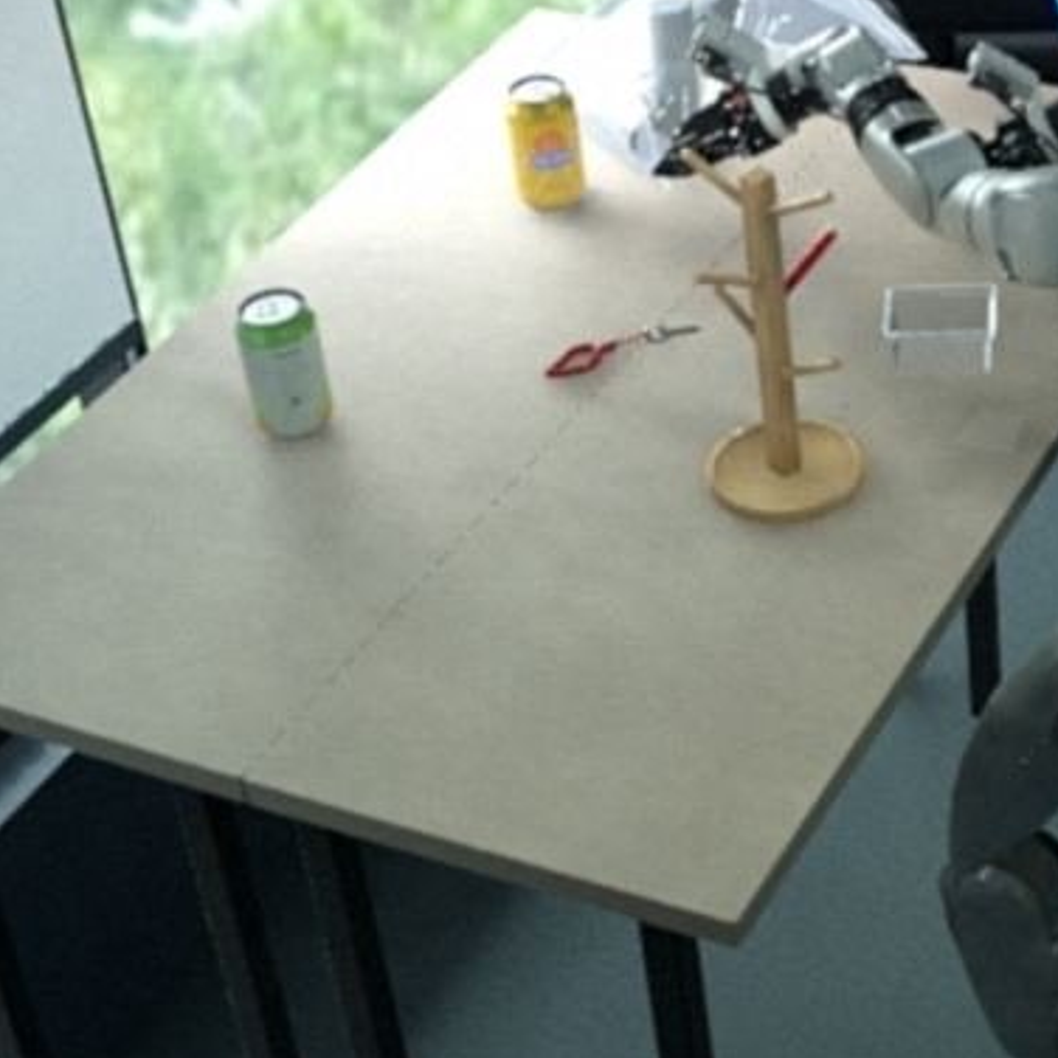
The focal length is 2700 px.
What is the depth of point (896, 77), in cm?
210.7
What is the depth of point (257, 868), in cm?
293.3
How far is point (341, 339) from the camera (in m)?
2.337
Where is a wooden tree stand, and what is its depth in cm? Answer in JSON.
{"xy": [803, 482], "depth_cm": 209.5}
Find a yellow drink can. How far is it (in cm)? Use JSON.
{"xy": [541, 178], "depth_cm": 246.5}
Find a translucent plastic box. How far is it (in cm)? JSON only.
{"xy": [915, 319], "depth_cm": 226.2}
